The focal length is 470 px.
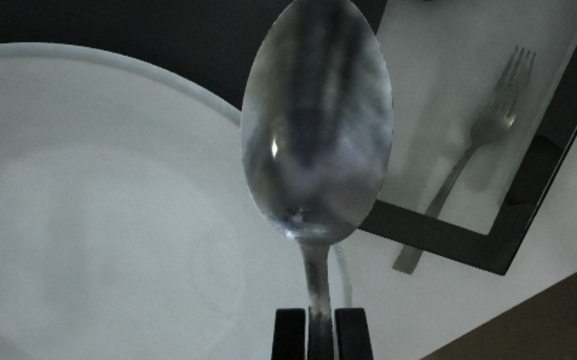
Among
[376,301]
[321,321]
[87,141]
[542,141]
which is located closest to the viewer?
[321,321]

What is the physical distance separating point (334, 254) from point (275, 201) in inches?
1.92

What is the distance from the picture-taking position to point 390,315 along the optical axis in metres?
0.43

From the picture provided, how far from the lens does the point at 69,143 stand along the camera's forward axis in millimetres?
148

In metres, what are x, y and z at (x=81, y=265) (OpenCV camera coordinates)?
(-0.071, 0.029, 0.167)

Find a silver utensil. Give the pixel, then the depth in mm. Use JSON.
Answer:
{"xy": [323, 121], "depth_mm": 104}

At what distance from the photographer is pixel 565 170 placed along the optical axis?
1.234 ft

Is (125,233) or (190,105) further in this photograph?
(125,233)

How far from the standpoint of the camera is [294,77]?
0.323 feet

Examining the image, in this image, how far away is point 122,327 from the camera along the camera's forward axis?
178mm

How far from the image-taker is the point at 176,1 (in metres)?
0.14

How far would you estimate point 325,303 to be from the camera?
0.10 m

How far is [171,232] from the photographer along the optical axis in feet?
0.53

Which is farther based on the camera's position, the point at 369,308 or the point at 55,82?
the point at 369,308

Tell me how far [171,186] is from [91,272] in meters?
0.04

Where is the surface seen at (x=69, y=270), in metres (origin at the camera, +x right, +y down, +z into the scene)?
(-0.075, 0.031, 0.167)

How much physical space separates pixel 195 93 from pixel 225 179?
33 mm

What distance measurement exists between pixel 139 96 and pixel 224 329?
93mm
